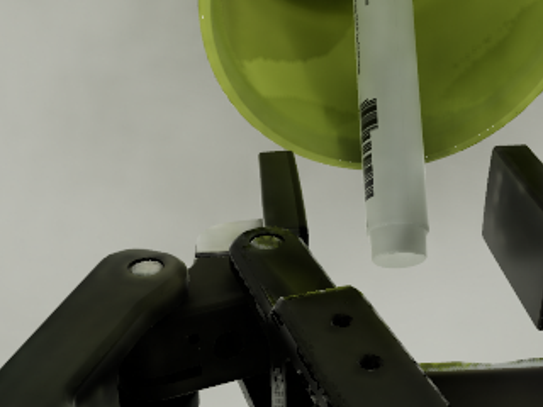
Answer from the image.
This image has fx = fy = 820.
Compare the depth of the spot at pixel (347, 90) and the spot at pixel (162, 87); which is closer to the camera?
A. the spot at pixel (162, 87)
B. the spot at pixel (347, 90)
B
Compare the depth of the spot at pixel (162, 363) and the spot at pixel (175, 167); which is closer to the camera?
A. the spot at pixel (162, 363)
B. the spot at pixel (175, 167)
A
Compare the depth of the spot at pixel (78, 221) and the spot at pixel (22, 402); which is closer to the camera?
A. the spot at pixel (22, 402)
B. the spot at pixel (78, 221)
A
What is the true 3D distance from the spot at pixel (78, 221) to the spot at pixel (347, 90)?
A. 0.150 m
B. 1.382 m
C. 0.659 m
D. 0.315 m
A
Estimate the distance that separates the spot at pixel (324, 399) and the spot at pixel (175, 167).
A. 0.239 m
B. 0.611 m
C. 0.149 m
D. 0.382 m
A
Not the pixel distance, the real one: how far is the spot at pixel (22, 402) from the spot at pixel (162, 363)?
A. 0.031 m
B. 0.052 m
A
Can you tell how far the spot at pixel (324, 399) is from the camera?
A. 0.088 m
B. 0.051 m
A
